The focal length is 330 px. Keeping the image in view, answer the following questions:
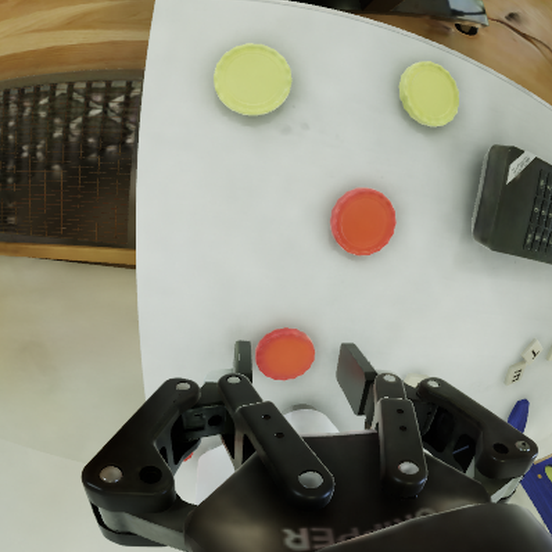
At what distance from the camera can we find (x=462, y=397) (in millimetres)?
109

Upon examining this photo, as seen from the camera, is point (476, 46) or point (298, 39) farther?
point (476, 46)

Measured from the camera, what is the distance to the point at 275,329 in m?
0.172

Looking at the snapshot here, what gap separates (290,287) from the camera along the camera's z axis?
165mm

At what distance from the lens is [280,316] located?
0.171 meters

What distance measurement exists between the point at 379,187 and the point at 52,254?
2.818 feet

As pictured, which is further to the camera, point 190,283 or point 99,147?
point 99,147

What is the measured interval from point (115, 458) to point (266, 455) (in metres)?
0.039

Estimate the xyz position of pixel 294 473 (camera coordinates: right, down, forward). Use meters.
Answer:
(0.005, 0.046, 0.067)

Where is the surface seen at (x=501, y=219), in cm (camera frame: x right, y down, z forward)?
(11.1, -2.9, 13.6)

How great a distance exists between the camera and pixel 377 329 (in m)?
0.181

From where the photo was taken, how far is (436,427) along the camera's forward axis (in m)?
0.123

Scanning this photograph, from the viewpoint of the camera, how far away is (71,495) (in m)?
0.234

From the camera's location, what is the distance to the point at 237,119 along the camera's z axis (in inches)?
5.19

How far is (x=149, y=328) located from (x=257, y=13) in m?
0.164

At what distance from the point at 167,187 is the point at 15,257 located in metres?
0.892

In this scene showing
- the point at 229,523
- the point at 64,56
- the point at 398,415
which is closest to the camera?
the point at 229,523
